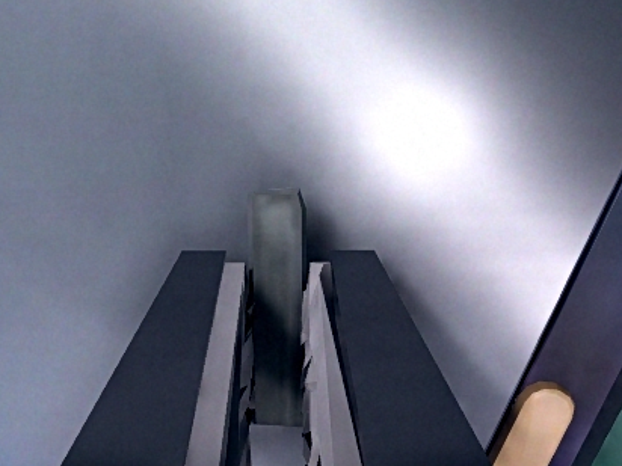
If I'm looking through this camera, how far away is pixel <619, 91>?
2.8 inches

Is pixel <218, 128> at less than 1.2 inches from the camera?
no

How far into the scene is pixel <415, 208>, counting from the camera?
2.9 inches

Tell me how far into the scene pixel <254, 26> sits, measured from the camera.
2.7 inches

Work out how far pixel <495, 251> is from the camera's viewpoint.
3.0 inches

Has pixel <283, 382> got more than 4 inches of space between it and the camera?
no

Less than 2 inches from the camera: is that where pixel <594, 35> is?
no

